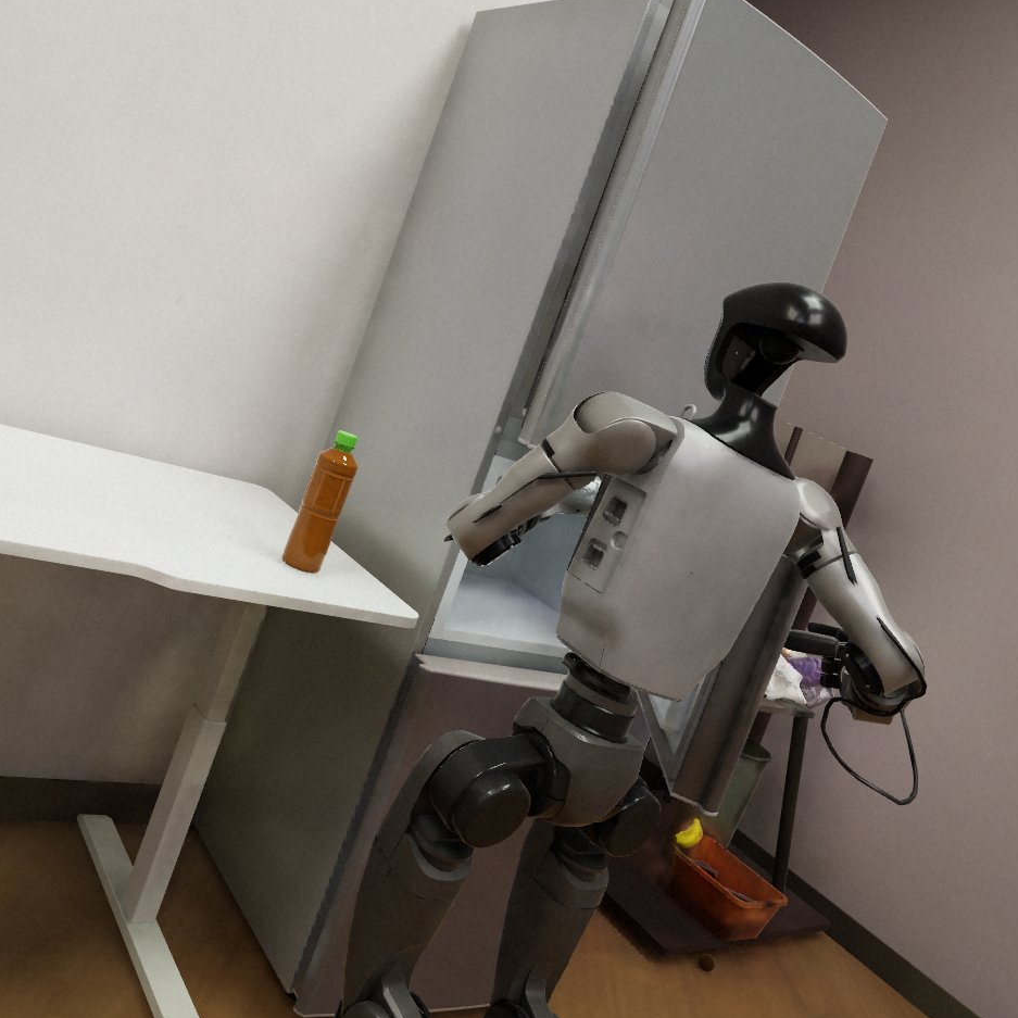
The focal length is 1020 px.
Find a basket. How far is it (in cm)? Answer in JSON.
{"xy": [727, 893], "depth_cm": 232.0}
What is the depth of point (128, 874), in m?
1.83
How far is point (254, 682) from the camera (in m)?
2.00
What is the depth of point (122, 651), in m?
1.95
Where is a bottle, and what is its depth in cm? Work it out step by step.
Position in the image: (306, 551)
Edge pixels: (298, 570), (344, 445)
Size in pixels = √((344 − 298)² + (570 − 445)²) = 133 px
True size ≈ 19.4 cm
Distance from the camera = focal length × true size ÷ size in pixels = 1020 × 19.4 ÷ 133 = 148.8 cm
